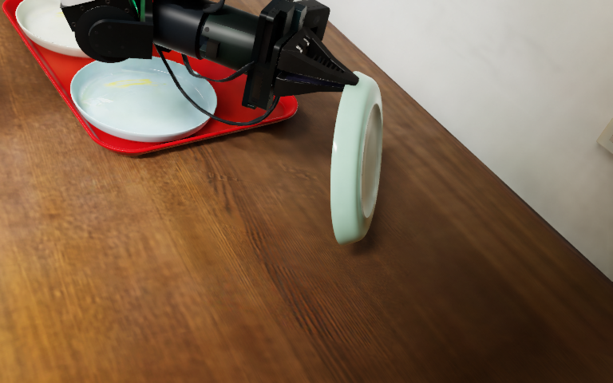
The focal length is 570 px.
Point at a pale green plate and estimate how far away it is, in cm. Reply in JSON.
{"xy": [357, 190], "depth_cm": 53.7}
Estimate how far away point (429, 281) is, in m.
0.648
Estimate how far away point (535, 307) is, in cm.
65.7
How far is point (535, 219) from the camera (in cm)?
78.5
